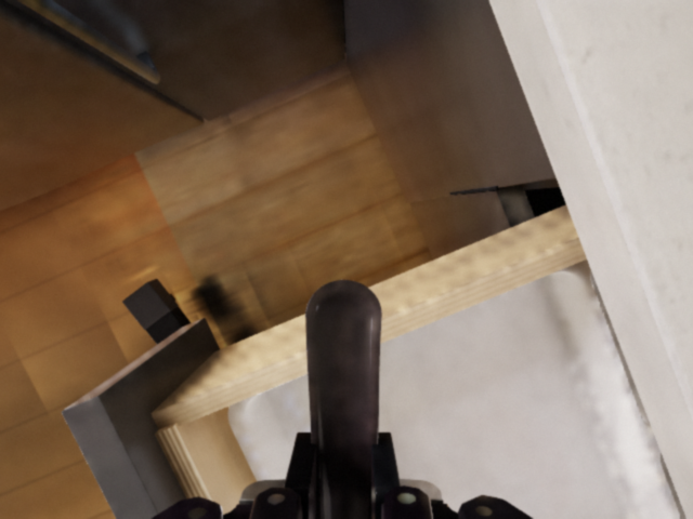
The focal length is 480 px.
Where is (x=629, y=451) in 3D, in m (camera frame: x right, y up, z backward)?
(0.180, -0.122, -0.305)

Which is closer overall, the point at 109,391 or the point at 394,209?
the point at 109,391

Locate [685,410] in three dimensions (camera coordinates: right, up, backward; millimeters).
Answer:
(118, -53, -168)

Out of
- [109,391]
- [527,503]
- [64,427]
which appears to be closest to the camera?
[109,391]

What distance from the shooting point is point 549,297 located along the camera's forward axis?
0.317 metres

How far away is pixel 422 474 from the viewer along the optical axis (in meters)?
0.336

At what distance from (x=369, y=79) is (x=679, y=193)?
0.609 meters

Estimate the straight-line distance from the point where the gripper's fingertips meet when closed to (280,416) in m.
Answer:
0.171

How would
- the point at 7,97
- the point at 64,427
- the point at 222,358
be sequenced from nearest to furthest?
the point at 222,358 < the point at 7,97 < the point at 64,427

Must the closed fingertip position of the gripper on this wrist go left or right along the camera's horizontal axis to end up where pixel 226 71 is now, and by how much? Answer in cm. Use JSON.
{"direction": "left", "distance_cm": 17.6}

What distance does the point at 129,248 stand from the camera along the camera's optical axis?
3.558 ft

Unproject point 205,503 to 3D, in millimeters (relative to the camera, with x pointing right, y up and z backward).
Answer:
(-35, -60, -119)

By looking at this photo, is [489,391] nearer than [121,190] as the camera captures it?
Yes

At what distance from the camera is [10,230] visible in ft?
3.561

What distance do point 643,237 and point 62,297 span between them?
47.33 inches

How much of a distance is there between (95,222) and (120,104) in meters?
0.518

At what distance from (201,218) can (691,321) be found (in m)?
1.019

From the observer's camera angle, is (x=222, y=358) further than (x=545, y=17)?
Yes

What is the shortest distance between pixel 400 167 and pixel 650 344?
2.135 feet

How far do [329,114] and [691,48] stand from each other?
938 mm

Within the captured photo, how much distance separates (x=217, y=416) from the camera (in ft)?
0.950

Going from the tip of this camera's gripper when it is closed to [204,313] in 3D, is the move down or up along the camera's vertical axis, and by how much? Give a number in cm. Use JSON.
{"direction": "down", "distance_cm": 5.2}

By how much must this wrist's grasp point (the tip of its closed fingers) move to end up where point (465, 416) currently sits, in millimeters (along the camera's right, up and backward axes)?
(81, -39, -164)

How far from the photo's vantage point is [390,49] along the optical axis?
1.594 feet

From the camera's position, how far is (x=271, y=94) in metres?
1.041

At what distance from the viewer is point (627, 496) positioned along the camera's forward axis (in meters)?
0.333

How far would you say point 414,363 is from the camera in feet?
1.071
